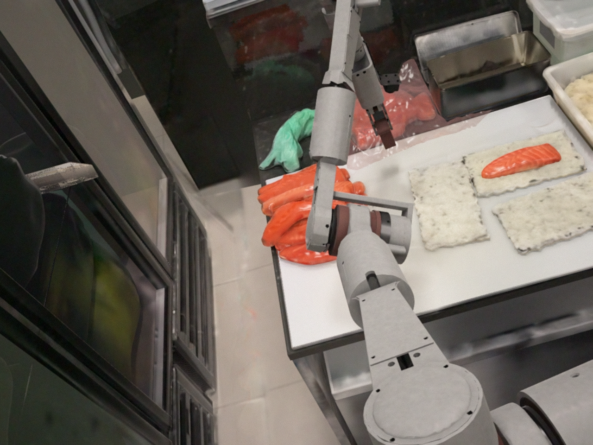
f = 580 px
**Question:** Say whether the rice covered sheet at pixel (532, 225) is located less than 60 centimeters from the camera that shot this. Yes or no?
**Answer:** No

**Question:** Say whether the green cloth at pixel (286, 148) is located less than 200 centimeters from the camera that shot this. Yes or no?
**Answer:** Yes

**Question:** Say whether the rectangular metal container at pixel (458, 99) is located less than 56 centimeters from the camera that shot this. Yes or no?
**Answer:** No

